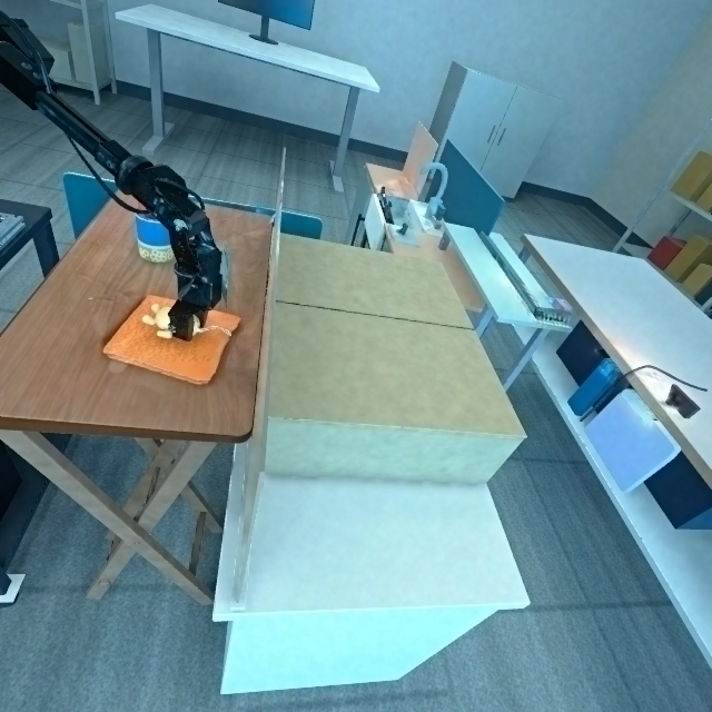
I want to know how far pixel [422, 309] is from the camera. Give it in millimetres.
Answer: 795
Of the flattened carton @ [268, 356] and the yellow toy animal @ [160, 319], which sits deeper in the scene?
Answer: yellow toy animal
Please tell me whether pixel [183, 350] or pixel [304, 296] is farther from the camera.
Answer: pixel [304, 296]
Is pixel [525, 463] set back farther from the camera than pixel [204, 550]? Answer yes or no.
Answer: Yes
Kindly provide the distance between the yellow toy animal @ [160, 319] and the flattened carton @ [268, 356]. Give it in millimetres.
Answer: 279
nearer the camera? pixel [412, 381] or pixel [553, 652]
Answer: pixel [412, 381]
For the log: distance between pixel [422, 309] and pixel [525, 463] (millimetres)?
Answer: 1047
